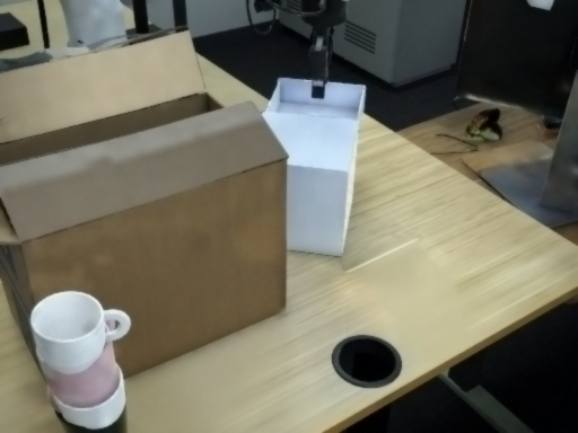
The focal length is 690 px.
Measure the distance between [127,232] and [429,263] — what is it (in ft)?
1.716

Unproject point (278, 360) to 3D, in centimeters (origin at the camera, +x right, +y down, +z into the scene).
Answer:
(-1.4, 19.2, 92.9)

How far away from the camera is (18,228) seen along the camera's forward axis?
27.73 inches

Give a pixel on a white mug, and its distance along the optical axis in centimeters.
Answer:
(52, 323), 65.8 centimeters

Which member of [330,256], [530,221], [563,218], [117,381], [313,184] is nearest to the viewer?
[117,381]

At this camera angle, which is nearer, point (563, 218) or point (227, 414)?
point (227, 414)

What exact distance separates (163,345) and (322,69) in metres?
0.490

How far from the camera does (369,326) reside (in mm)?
983

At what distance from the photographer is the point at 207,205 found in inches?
32.04

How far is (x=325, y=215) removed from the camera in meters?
1.064

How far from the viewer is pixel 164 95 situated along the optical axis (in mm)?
953

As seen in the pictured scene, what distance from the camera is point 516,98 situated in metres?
1.379

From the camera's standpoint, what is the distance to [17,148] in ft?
2.858

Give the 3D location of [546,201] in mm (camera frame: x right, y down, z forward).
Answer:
(504, -30, 1356)

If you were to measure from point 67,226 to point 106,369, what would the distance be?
0.514 ft

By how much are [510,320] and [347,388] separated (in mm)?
275

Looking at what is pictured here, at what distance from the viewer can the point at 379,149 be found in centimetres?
138.2

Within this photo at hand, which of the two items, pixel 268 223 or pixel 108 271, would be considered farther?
pixel 268 223
